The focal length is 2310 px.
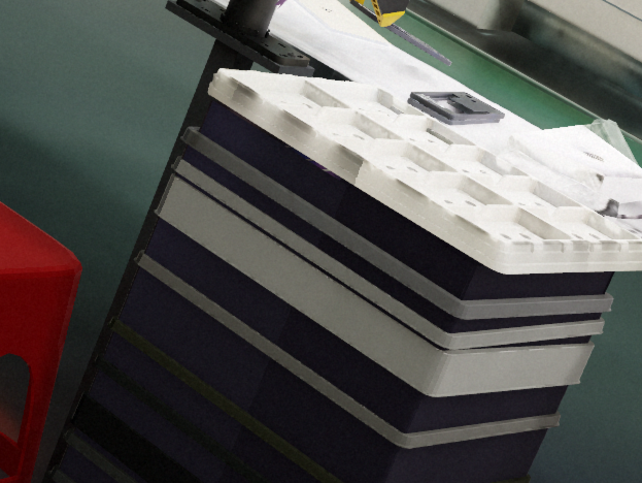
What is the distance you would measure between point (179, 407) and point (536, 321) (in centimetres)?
45.5

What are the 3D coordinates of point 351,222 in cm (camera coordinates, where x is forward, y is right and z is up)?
(271.6, 3.6, 2.2)

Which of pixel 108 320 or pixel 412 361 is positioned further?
pixel 108 320

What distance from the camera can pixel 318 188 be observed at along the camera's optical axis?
2.744 metres

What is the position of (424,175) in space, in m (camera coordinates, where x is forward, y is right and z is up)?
(2.816, 0.126, 0.080)

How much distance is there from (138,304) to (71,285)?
124 millimetres

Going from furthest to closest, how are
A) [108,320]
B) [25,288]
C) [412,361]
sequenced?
1. [108,320]
2. [25,288]
3. [412,361]

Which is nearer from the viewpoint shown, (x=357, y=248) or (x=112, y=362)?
(x=357, y=248)

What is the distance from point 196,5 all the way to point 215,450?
64.7 cm

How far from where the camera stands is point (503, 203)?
2.790 metres

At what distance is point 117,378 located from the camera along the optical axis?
114.66 inches

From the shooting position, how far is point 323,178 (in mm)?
2740

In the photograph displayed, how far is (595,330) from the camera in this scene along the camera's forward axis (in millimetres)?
2893

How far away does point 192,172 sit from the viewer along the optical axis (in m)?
2.840

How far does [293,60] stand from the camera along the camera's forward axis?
305.2 centimetres

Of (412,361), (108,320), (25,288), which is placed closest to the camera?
(412,361)

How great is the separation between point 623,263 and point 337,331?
1.237 ft

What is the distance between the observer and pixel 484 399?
9.110ft

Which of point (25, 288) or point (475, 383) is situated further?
point (25, 288)

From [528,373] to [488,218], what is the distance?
0.692ft

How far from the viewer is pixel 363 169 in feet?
8.829

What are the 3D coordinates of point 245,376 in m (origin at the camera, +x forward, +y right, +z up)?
(2.801, -0.091, -0.163)

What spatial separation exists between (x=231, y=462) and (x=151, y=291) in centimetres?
24.4
